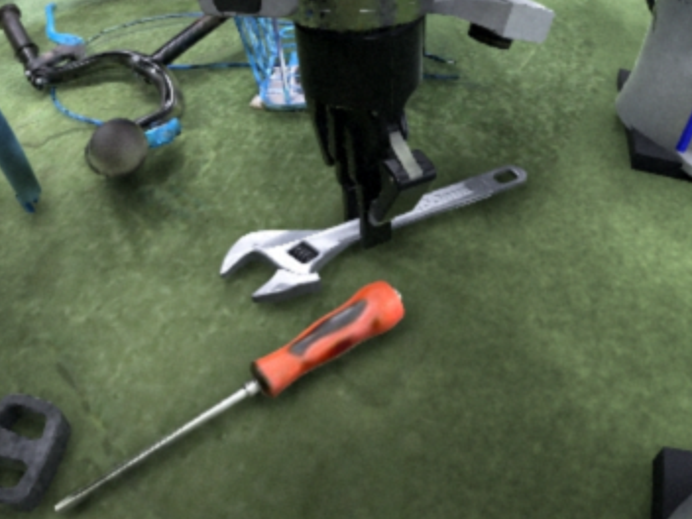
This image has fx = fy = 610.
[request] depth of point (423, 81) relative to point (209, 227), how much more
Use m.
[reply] 0.14
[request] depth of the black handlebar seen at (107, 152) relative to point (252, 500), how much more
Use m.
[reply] 0.07
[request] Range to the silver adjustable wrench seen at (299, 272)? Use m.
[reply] 0.41
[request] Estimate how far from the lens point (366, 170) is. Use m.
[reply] 0.39
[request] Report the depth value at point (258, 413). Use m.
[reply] 0.36
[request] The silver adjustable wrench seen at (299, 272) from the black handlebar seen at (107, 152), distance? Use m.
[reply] 0.16
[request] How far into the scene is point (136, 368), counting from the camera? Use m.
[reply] 0.38
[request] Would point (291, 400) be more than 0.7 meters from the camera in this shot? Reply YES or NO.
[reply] NO
